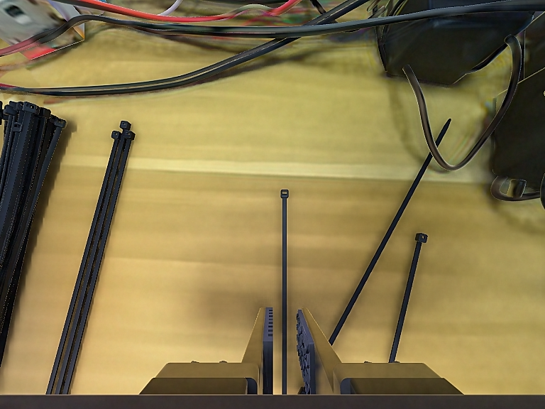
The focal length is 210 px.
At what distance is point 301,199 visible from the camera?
0.454 feet

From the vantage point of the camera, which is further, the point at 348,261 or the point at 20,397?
the point at 348,261

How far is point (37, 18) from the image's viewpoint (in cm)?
13.7

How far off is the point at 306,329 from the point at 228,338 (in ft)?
0.195

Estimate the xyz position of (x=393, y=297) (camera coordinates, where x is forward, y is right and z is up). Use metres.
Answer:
(0.129, 0.074, -0.057)

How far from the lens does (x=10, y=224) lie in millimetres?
124

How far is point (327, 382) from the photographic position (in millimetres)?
62

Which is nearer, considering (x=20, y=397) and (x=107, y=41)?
(x=20, y=397)

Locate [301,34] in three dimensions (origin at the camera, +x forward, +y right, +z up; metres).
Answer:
(0.127, 0.017, 0.102)

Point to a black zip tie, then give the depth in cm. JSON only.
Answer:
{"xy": [283, 356], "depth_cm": 12.3}

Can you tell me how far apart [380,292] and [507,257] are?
8.3 centimetres

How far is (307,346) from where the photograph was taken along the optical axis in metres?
0.083

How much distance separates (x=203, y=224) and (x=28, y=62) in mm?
182

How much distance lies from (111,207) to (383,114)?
19.3 cm

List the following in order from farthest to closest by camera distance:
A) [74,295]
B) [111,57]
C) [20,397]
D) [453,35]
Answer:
[111,57] > [74,295] > [453,35] > [20,397]

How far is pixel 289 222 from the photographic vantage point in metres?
0.136

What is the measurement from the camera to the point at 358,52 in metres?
0.153

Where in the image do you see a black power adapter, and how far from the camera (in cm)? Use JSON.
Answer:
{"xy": [468, 37], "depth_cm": 11.0}

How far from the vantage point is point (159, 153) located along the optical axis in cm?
14.5
